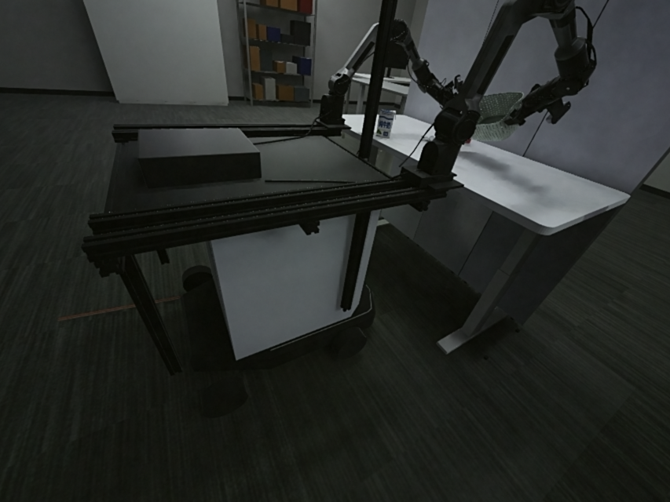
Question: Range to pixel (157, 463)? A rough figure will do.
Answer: 0.81 m.

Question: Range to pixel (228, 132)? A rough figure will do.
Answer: 0.79 m.

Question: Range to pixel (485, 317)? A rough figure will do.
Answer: 1.19 m.

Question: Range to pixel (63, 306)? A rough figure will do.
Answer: 1.21 m.

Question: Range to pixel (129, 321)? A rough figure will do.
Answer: 1.18 m.

